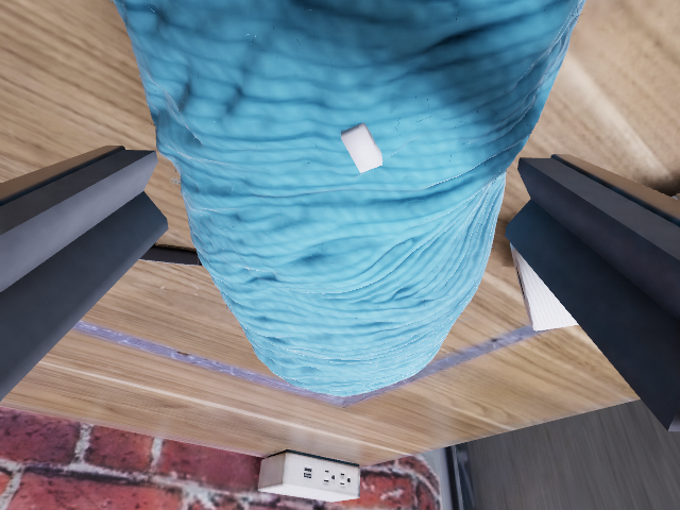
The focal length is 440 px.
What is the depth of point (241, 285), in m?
0.133
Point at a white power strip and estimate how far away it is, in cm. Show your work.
Location: (332, 477)
Edge pixels: (260, 468), (360, 483)
Size in pixels = sqrt((360 - 260)^2 + (483 - 468)^2) = 101 px
Physical size ≈ 15.4 cm
Distance = focal length * physical size / size in pixels = 440 * 15.4 / 101 = 67.1 cm
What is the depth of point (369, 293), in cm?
12.2
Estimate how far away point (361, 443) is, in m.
0.604
